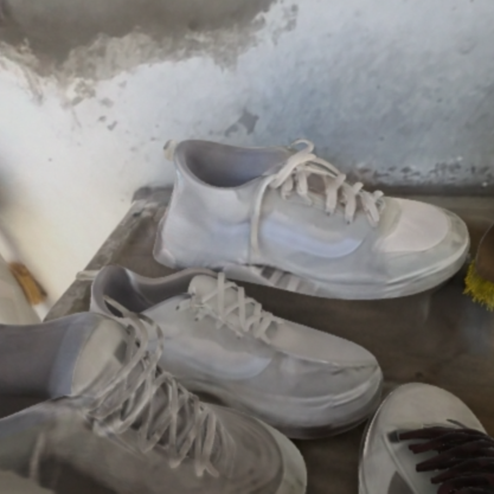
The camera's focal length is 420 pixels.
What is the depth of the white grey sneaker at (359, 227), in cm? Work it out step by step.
Real size ≈ 27.5 cm
Edges: (173, 191), (468, 248)
Size in the image = √((468 − 173)² + (248 − 191)²) = 300 px
Depth = focal length × real size ÷ size in the image = 420 × 27.5 ÷ 300 = 38.5 cm
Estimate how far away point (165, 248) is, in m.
0.450
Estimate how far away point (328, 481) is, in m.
0.327
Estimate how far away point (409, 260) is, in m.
0.374
